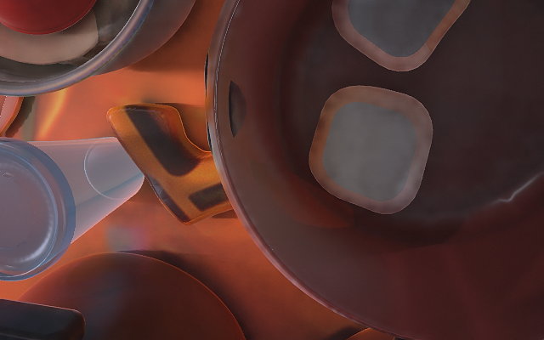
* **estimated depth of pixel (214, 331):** 0.425 m
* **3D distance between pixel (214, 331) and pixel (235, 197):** 0.212 m
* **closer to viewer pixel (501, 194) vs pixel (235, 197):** Pixel (235, 197)
